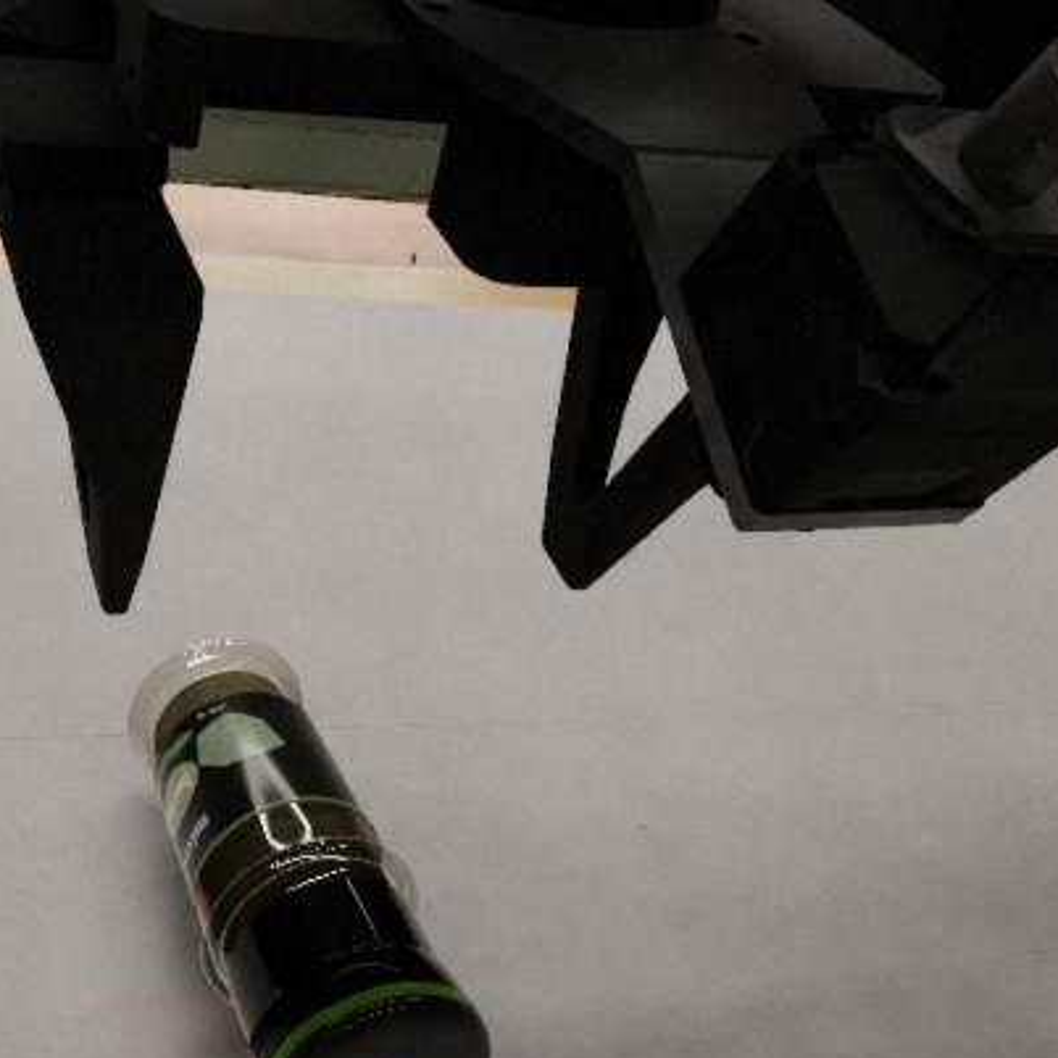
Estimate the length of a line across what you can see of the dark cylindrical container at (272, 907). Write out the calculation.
Physical span ~ 3.8 cm
Endpoints: (203, 936), (399, 856)
Apparent span = sqrt((399 - 203)**2 + (936 - 856)**2) = 212 px
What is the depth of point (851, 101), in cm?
18.4
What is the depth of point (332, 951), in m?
0.25
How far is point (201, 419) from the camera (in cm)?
51.7
